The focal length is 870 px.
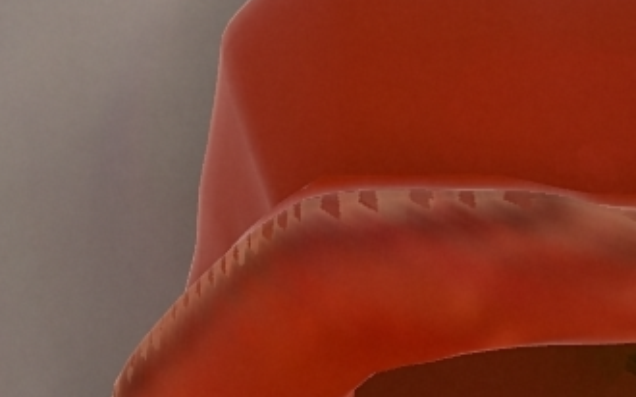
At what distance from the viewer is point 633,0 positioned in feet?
0.45

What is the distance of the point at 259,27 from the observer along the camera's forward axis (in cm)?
14.7

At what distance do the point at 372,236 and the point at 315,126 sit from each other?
4.1 cm

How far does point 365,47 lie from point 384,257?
53 millimetres

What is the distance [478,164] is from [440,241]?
1.22 inches

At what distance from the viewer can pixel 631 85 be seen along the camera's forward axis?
124 millimetres

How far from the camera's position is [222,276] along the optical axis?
8.6cm

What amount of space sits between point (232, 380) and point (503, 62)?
66 mm

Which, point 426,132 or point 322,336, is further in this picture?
point 426,132

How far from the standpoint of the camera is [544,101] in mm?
121

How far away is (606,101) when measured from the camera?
0.12m

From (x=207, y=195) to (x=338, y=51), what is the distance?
4.2 centimetres

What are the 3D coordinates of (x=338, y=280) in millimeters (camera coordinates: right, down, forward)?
(2, 8, 83)

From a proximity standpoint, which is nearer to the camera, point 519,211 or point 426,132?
point 519,211

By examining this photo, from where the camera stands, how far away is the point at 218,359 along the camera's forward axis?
0.274 ft

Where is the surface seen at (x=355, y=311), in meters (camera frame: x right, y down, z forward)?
(0.003, 0.011, 0.083)

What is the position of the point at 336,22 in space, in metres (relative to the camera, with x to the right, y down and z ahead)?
(0.003, -0.027, 0.134)

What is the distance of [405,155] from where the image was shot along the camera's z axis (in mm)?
114

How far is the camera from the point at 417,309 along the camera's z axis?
0.08 m

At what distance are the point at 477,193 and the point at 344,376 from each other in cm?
2.2
